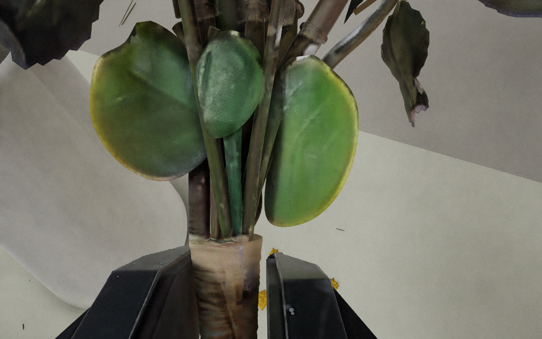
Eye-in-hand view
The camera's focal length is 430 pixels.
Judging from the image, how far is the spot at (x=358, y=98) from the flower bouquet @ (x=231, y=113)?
23.4 cm.

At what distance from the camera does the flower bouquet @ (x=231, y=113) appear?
6.2 cm.

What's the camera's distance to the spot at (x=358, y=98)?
28.4 cm.

